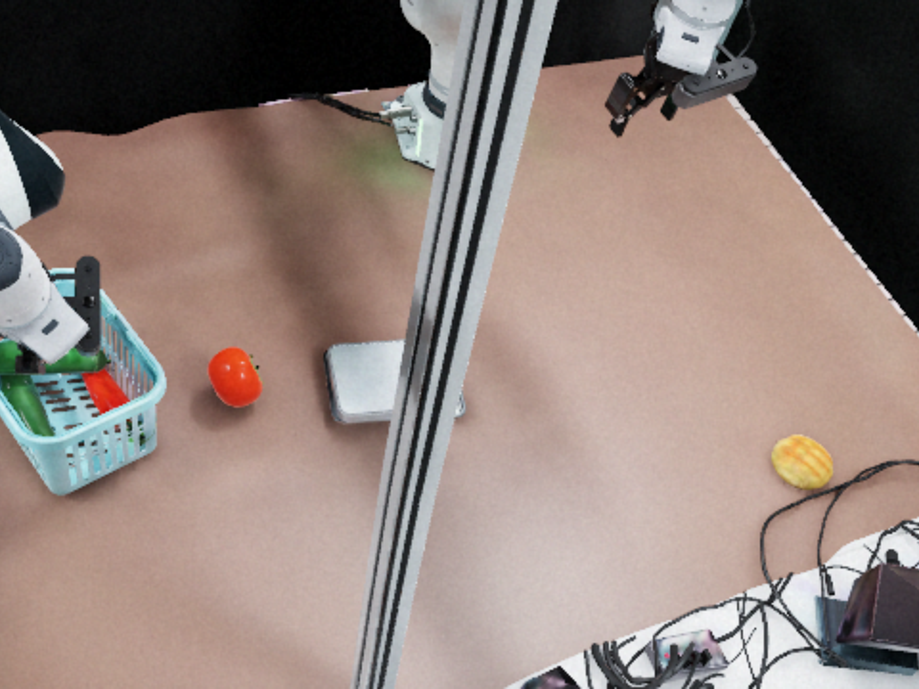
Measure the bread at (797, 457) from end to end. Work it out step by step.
True span ≈ 9.6 cm
Endpoints: (780, 440), (823, 483)
Apparent span = sqrt((823 - 780)^2 + (483 - 440)^2) = 61 px
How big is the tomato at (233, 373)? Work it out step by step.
True span ≈ 8.6 cm
Endpoints: (222, 350), (248, 403)
Apparent span = sqrt((248 - 222)^2 + (403 - 350)^2) = 59 px
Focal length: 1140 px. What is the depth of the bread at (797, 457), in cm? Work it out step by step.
Depth = focal length * true span / apparent span = 1140 * 9.6 / 61 = 179.4 cm
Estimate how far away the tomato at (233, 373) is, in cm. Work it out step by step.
Depth = focal length * true span / apparent span = 1140 * 8.6 / 59 = 166.2 cm
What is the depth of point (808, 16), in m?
2.257
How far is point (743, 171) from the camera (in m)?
2.301
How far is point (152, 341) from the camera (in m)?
1.745
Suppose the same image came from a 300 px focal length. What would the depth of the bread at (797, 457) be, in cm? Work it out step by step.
Depth = focal length * true span / apparent span = 300 * 9.6 / 61 = 47.2 cm
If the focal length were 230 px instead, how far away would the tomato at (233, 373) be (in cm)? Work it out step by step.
Depth = focal length * true span / apparent span = 230 * 8.6 / 59 = 33.5 cm
